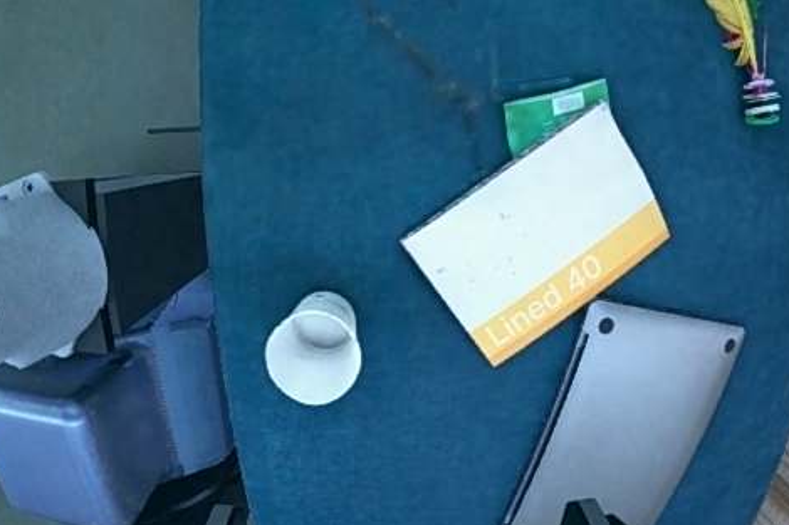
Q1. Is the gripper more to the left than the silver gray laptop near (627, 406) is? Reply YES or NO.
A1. YES.

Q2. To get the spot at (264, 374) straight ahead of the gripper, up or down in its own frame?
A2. Down.

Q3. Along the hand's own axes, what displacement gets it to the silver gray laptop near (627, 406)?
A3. 23.9 cm right / 15.3 cm down / 27.8 cm forward.

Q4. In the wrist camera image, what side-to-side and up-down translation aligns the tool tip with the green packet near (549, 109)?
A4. 13.2 cm right / 12.5 cm up.

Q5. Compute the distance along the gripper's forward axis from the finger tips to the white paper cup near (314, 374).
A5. 24.8 cm.

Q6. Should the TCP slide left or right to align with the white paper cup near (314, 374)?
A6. Left.

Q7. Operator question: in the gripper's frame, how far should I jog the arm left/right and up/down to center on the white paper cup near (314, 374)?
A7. 6.0 cm left / 8.7 cm down.

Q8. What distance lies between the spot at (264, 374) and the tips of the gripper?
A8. 33.7 cm.

